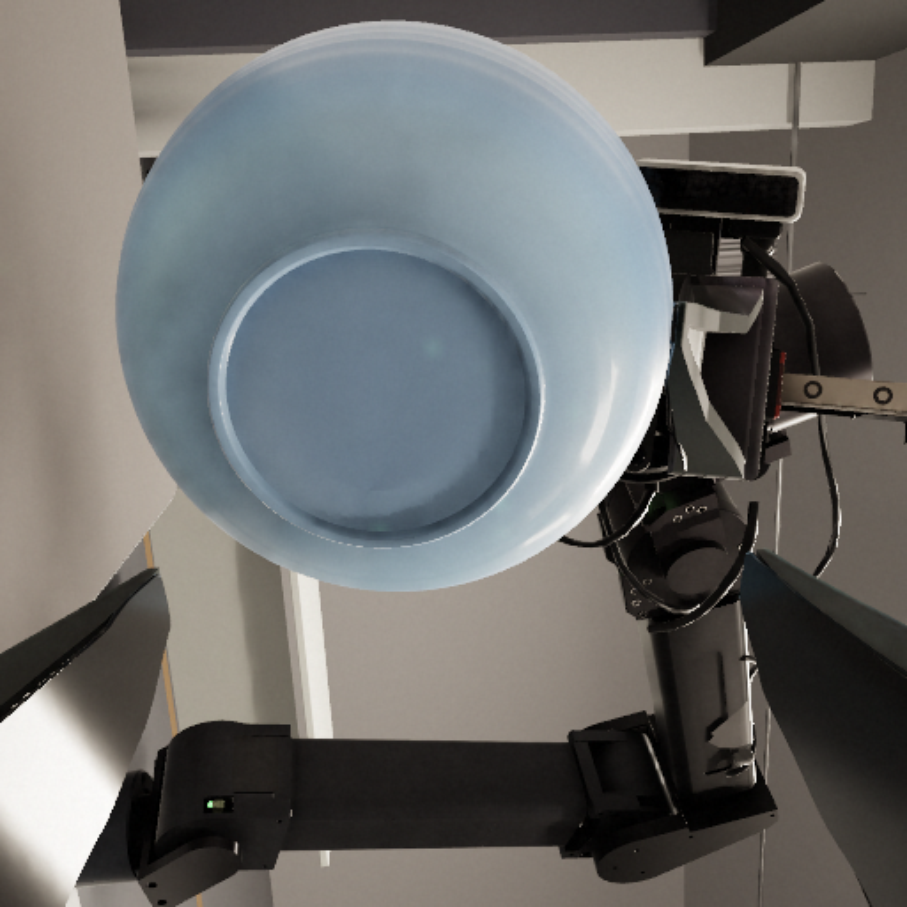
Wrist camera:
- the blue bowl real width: 4in
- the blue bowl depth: 6in
